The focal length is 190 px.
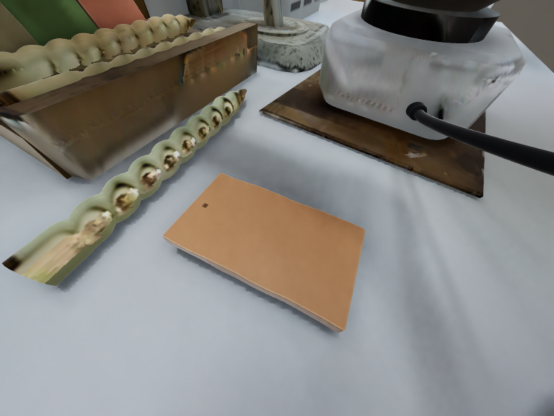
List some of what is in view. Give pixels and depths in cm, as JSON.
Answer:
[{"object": "white hot plate", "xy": [383, 65], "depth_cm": 14.4}, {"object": "wooden tray", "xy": [50, 120], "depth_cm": 10.0}, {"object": "black power cable", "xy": [542, 157], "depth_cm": 6.2}, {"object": "upright cylinder", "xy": [270, 12], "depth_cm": 27.7}, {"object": "dark brown board", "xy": [330, 123], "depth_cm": 17.7}, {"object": "green twisted candle", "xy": [50, 250], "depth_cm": 8.4}]

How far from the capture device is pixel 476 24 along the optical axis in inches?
4.94

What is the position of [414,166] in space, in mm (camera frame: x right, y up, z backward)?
(107, 32, -148)

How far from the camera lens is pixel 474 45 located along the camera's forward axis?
0.131 meters

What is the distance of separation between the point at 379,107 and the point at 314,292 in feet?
0.549

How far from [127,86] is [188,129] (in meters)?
0.043

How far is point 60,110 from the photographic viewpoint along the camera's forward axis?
0.101 metres

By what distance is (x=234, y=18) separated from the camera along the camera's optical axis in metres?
0.319

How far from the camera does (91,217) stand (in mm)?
94

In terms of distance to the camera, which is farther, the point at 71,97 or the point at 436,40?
the point at 436,40

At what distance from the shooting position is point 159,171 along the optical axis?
0.120 m

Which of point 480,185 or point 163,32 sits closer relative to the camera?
point 480,185

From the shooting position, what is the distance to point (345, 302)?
0.078 m

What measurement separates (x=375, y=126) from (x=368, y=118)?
0.013 meters

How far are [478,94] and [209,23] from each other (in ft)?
1.178

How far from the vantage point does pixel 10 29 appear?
131 mm

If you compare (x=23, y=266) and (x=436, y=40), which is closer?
(x=23, y=266)

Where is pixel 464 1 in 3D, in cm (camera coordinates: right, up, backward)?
(12.1, 13.3, -12.2)
